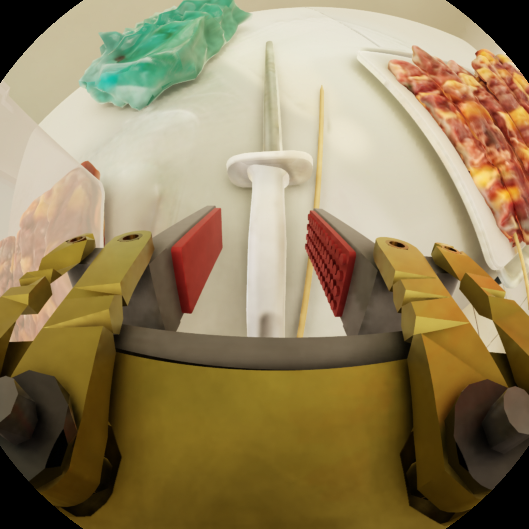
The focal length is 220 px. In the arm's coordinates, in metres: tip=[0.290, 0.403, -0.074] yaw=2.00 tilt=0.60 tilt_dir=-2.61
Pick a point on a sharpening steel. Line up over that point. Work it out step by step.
Sharpening steel: at (257, 166)
Spot straight below the gripper: (264, 234)
Error right in the image ≈ -0.006 m
Error up in the image ≈ 0.045 m
Image right, in the arm's axes = (cos(yaw), sin(yaw)) = (cos(2.00), sin(2.00)) = (-0.416, 0.909)
Image up, in the arm's axes = (-sin(yaw), cos(yaw)) = (-0.909, -0.416)
Move = error right * image right + error up * image up = -0.006 * (-0.416, 0.909) + 0.045 * (-0.909, -0.416) = (-0.038, -0.024) m
Goal = tip + move = (0.290, 0.403) + (-0.038, -0.024) = (0.252, 0.379) m
Distance to move = sqrt((-0.038)^2 + (-0.024)^2) = 0.045 m
Lined up already (within 0.02 m)? 0.045 >= 0.02, so no
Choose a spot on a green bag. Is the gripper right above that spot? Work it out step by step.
Green bag: at (182, 56)
Spot straight below the gripper: (264, 234)
Error right in the image ≈ -0.091 m
Error up in the image ≈ 0.198 m
Image right, in the arm's axes = (cos(yaw), sin(yaw)) = (cos(2.00), sin(2.00)) = (-0.416, 0.909)
Image up, in the arm's axes = (-sin(yaw), cos(yaw)) = (-0.909, -0.416)
Move = error right * image right + error up * image up = -0.091 * (-0.416, 0.909) + 0.198 * (-0.909, -0.416) = (-0.142, -0.165) m
Goal = tip + move = (0.290, 0.403) + (-0.142, -0.165) = (0.148, 0.238) m
Distance to move = sqrt((-0.142)^2 + (-0.165)^2) = 0.218 m
Lined up (within 0.02 m)? 0.218 >= 0.02, so no
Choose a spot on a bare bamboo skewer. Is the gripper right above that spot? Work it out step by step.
Bare bamboo skewer: at (321, 155)
Spot straight below the gripper: (264, 234)
Error right in the image ≈ 0.041 m
Error up in the image ≈ 0.080 m
Image right, in the arm's axes = (cos(yaw), sin(yaw)) = (cos(2.00), sin(2.00)) = (-0.416, 0.909)
Image up, in the arm's axes = (-sin(yaw), cos(yaw)) = (-0.909, -0.416)
Move = error right * image right + error up * image up = 0.041 * (-0.416, 0.909) + 0.080 * (-0.909, -0.416) = (-0.090, 0.004) m
Goal = tip + move = (0.290, 0.403) + (-0.090, 0.004) = (0.200, 0.407) m
Distance to move = sqrt((-0.090)^2 + 0.004^2) = 0.090 m
Lined up (within 0.02 m)? 0.090 >= 0.02, so no
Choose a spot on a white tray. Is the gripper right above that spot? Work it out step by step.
White tray: at (473, 202)
Spot straight below the gripper: (264, 234)
Error right in the image ≈ 0.182 m
Error up in the image ≈ 0.044 m
Image right, in the arm's axes = (cos(yaw), sin(yaw)) = (cos(2.00), sin(2.00)) = (-0.416, 0.909)
Image up, in the arm's axes = (-sin(yaw), cos(yaw)) = (-0.909, -0.416)
Move = error right * image right + error up * image up = 0.182 * (-0.416, 0.909) + 0.044 * (-0.909, -0.416) = (-0.116, 0.147) m
Goal = tip + move = (0.290, 0.403) + (-0.116, 0.147) = (0.174, 0.550) m
Distance to move = sqrt((-0.116)^2 + 0.147^2) = 0.187 m
Lined up (within 0.02 m)? 0.187 >= 0.02, so no
